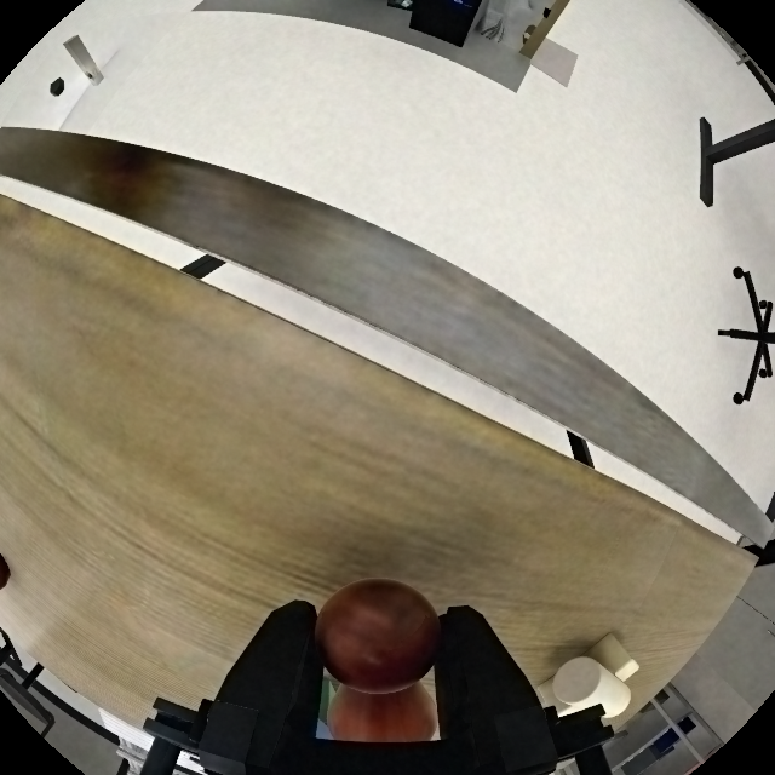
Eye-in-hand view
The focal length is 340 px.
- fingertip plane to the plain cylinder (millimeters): 9
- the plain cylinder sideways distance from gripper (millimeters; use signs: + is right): 104
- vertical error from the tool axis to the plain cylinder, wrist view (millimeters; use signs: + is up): -98
